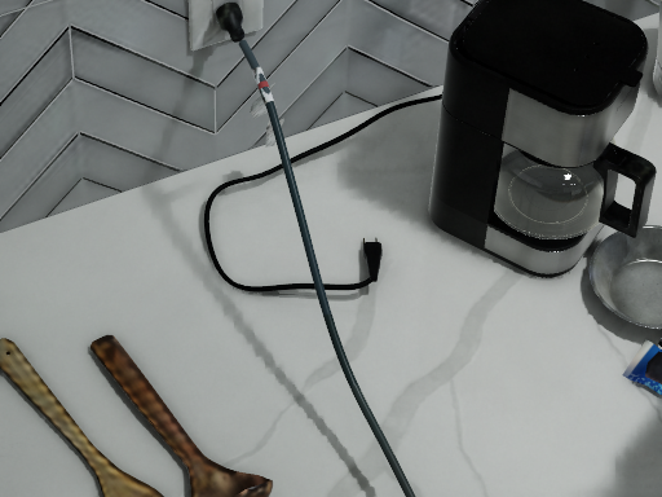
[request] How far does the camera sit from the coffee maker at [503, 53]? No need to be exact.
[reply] Its depth is about 2.0 m.
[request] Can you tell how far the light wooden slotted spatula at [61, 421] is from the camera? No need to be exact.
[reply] Maybe 2.0 m.
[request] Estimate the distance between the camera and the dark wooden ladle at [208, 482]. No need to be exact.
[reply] 2.0 m, roughly.
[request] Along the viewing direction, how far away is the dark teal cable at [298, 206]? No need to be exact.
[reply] Roughly 2.0 m.
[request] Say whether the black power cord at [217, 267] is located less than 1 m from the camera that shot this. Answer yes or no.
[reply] No.
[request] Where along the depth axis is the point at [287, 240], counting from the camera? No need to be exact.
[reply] Close to 2.2 m.
